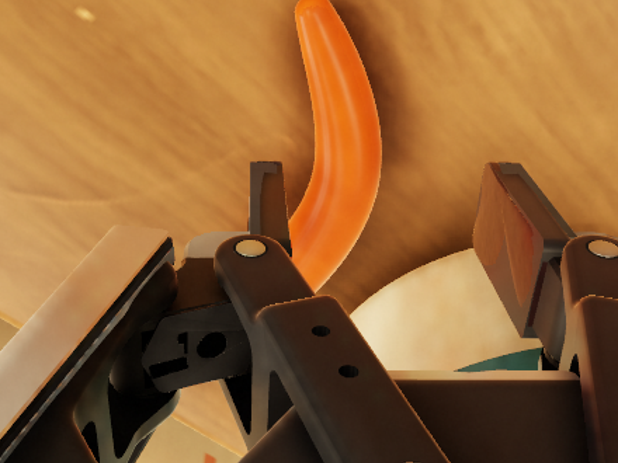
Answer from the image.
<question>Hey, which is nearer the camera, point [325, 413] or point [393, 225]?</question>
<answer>Point [325, 413]</answer>
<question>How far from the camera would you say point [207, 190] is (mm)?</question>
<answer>About 195 mm</answer>
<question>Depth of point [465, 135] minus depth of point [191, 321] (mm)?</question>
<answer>About 68 mm</answer>
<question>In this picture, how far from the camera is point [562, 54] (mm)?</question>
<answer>About 178 mm</answer>
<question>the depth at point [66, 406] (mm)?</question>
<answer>About 93 mm</answer>
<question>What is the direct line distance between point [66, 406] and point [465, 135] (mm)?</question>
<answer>About 125 mm</answer>
